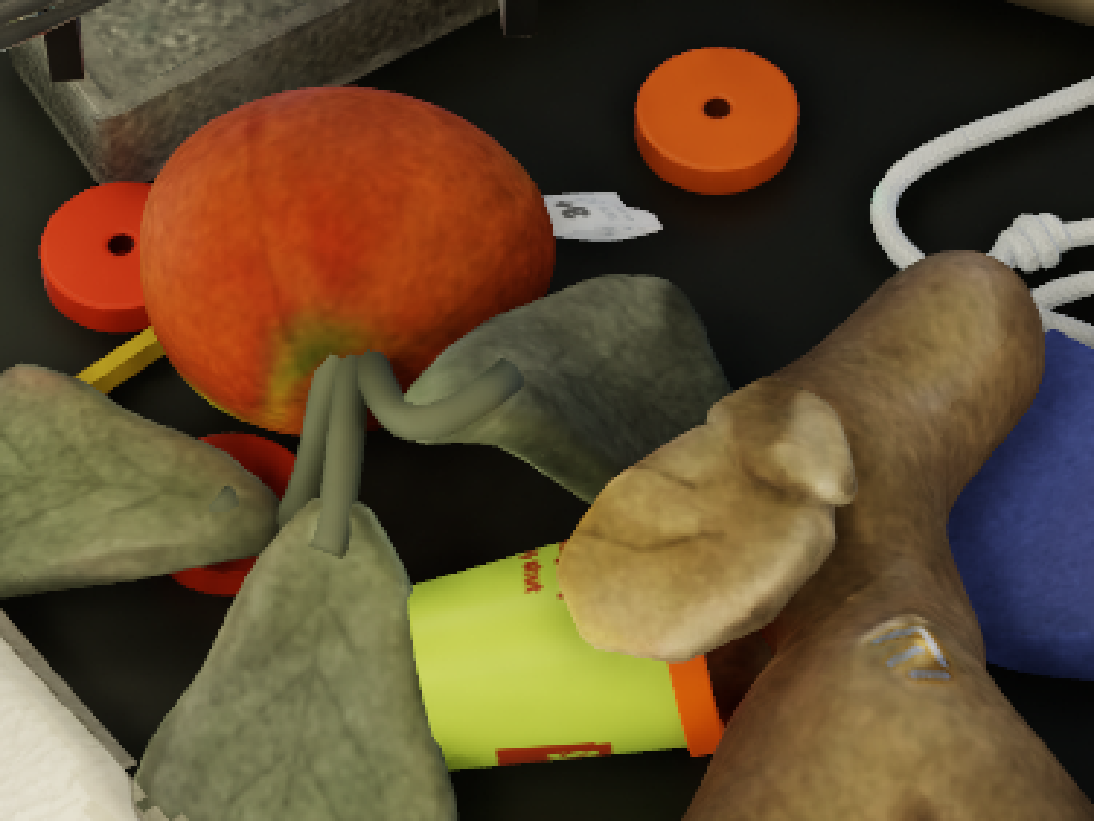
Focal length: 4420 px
### In the real world, how wide is the small orange disc at [743, 138]?
0.035 m.

